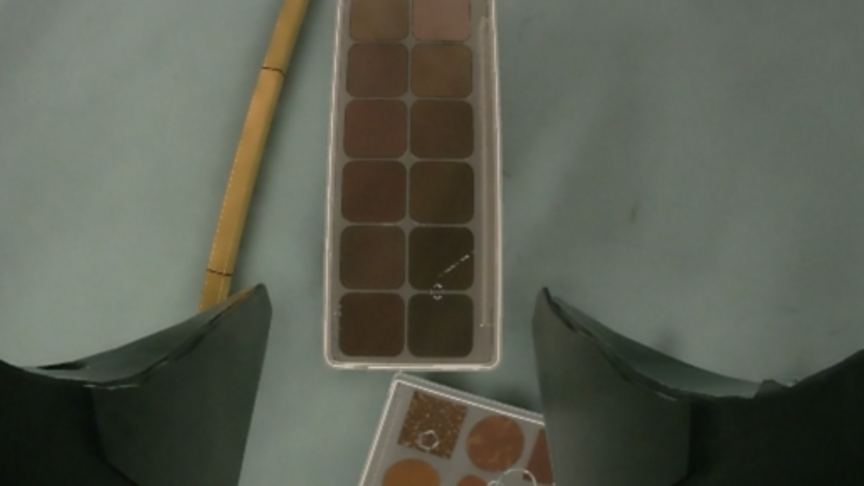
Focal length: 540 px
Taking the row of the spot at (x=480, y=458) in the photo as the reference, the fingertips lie above it.
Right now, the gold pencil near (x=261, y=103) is 78 mm from the gripper tips.
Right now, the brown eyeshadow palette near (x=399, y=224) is 24 mm from the gripper tips.
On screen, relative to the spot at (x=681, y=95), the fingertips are lower.
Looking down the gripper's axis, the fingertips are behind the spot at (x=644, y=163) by 51 mm.
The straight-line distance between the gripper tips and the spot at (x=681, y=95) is 124 mm.
